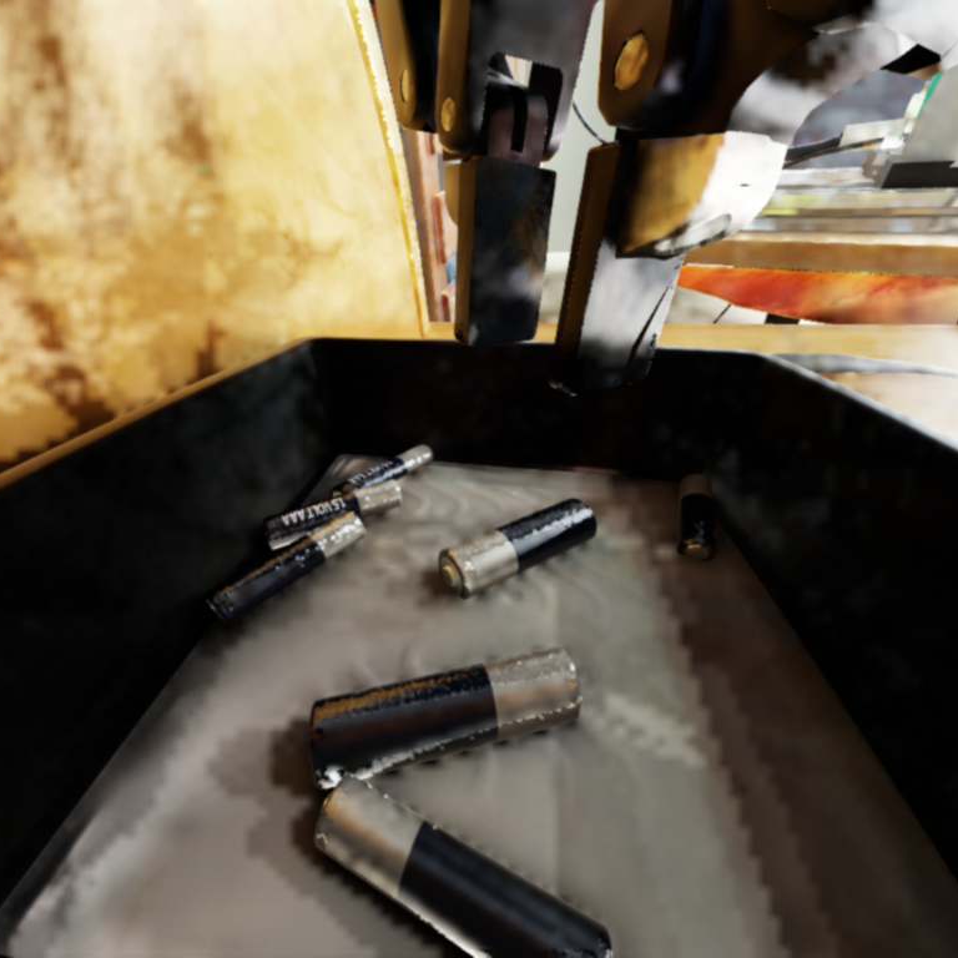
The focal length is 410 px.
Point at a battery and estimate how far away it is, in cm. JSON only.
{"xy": [484, 551], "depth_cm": 10.5}
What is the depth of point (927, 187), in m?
0.436
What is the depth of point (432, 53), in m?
0.093
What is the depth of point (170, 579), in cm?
9.0
